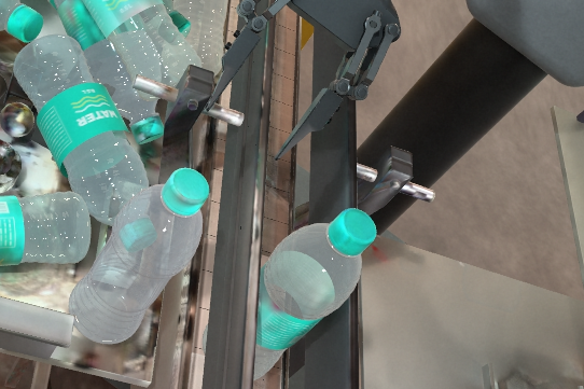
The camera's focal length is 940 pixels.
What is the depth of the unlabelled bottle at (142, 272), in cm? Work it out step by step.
Real size ≈ 5.7 cm
Edge pixels: (104, 246), (163, 287)
Apparent size = √((163 − 104)² + (287 − 246)²) = 72 px
Depth = focal length × real size ÷ apparent size = 940 × 5.7 ÷ 72 = 74.4 cm
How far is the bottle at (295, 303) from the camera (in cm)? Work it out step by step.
Real size ≈ 6.0 cm
Edge pixels: (262, 266), (315, 325)
Apparent size = √((315 − 262)² + (325 − 266)²) = 79 px
Depth = focal length × real size ÷ apparent size = 940 × 6.0 ÷ 79 = 71.4 cm
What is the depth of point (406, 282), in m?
1.138
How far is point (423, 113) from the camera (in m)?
1.371
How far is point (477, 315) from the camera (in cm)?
116.3
